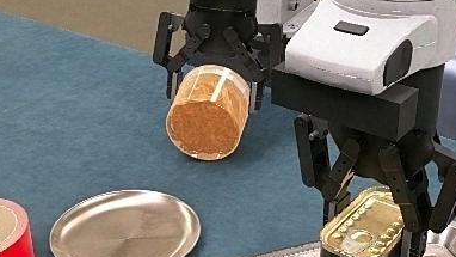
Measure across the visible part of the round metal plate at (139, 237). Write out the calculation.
Actual size ≈ 14.2 cm
Edges: (50, 234), (200, 234)
Size in the image = 200 - 50 = 150 px
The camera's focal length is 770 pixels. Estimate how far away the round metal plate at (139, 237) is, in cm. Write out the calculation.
Distance from the camera = focal length * actual size / size in the image = 770 * 14.2 / 150 = 72.9 cm
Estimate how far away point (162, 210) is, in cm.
76.9
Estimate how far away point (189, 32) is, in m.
0.857
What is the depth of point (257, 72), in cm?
84.8
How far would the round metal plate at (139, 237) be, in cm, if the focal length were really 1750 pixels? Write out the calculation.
Distance from the camera = focal length * actual size / size in the image = 1750 * 14.2 / 150 = 165.7 cm
